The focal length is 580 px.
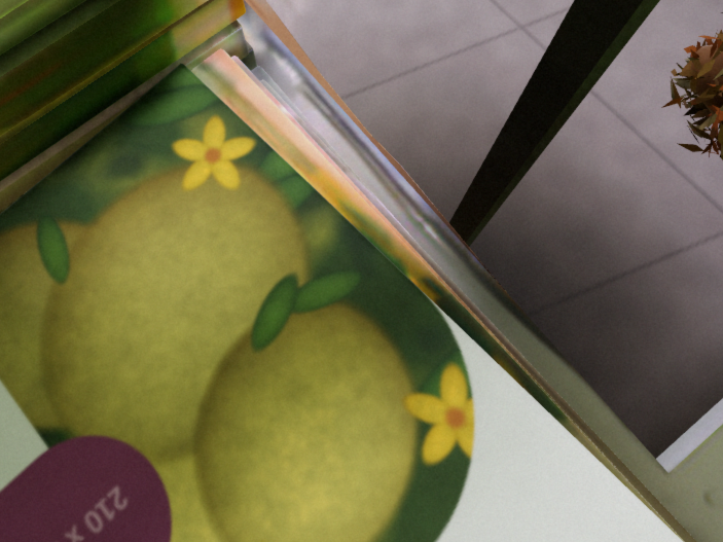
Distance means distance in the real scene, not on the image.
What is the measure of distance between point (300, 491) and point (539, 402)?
0.080 meters

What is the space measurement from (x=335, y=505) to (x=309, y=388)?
3.6 cm

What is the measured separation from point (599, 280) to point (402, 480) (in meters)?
1.087

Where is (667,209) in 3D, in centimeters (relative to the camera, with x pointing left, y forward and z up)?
(-60.7, 120.7, 12.5)

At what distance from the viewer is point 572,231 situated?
119.2cm

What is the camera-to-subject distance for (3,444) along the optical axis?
7.21 inches

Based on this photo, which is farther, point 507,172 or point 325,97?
point 507,172

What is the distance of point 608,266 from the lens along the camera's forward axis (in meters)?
1.177

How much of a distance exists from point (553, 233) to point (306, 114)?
1.009 m

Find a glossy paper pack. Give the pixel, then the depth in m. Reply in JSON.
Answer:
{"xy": [67, 50], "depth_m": 0.184}

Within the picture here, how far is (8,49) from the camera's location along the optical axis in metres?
0.177

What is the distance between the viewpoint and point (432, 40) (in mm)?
1285

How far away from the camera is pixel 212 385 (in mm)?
188

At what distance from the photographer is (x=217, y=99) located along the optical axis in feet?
0.709

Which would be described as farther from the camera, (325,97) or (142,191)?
(325,97)

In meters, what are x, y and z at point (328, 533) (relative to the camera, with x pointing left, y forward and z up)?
(0.010, 0.177, -0.078)

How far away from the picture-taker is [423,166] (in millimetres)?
1217

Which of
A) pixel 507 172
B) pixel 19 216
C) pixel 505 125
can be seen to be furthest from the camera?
pixel 507 172
